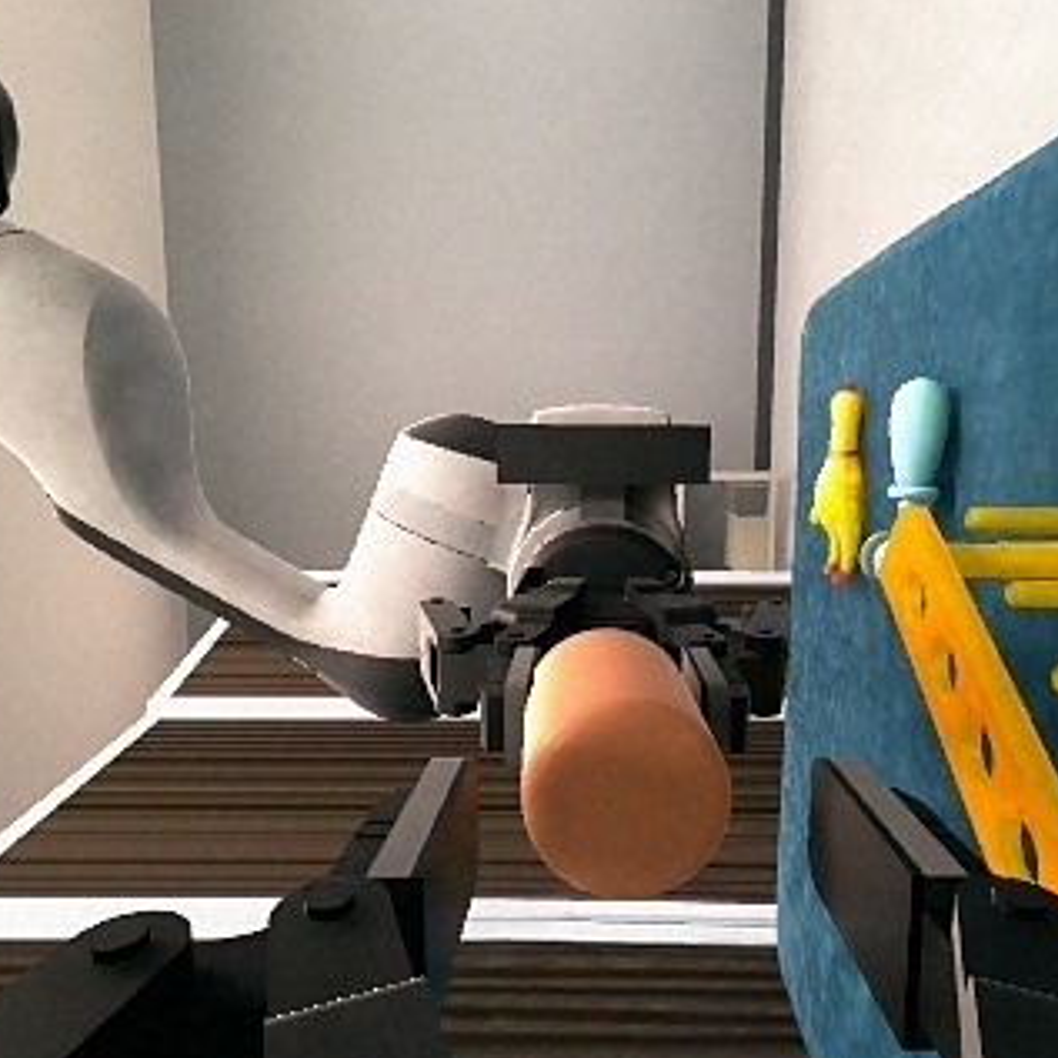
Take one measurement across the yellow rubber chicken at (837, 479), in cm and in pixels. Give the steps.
True size ≈ 14.8 cm
Opposite edges: (837, 391), (837, 584)
Size in the image = 584 − 391 = 193 px
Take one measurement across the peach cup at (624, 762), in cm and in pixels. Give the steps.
True size ≈ 3.5 cm
Opposite edges: (523, 762), (723, 762)
Size in the image = 723 − 523 = 200 px
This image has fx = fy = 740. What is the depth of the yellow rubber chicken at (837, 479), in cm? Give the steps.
Depth = focal length × true size / size in the image = 740 × 14.8 / 193 = 56.7 cm
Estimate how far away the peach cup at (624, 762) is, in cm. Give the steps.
Depth = focal length × true size / size in the image = 740 × 3.5 / 200 = 12.9 cm
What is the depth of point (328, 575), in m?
1.788
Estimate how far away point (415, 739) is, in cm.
128.5
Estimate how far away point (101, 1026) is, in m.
0.061
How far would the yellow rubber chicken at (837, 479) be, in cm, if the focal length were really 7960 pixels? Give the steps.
Depth = focal length × true size / size in the image = 7960 × 14.8 / 193 = 610.4 cm
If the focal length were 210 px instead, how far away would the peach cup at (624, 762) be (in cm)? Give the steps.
Depth = focal length × true size / size in the image = 210 × 3.5 / 200 = 3.7 cm
